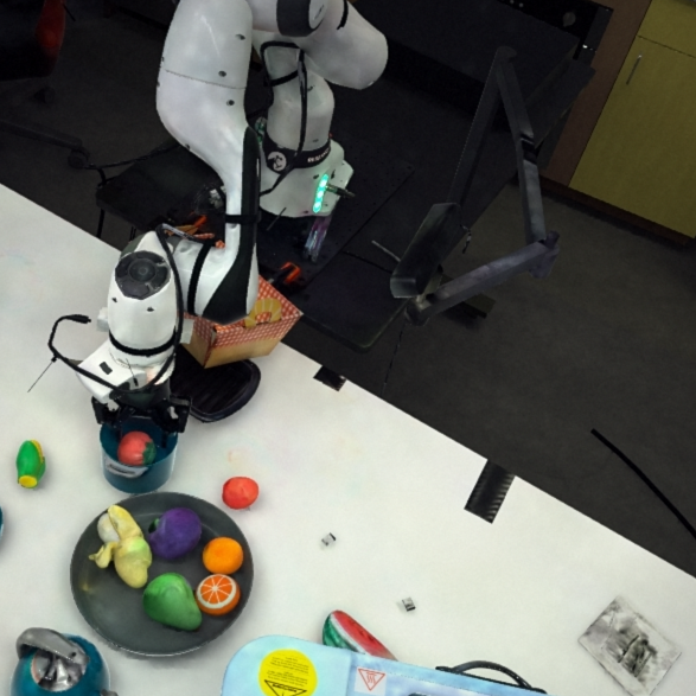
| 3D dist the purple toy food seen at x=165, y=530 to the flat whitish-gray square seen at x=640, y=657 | 71 centimeters |
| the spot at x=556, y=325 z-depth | 301 centimeters |
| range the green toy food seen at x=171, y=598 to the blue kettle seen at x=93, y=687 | 15 centimeters |
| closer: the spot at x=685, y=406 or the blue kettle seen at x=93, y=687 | the blue kettle seen at x=93, y=687 |
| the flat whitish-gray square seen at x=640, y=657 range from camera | 142 centimeters |
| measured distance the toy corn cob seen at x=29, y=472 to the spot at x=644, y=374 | 205 centimeters |
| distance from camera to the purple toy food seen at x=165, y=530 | 135 centimeters |
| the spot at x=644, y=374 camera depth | 293 centimeters |
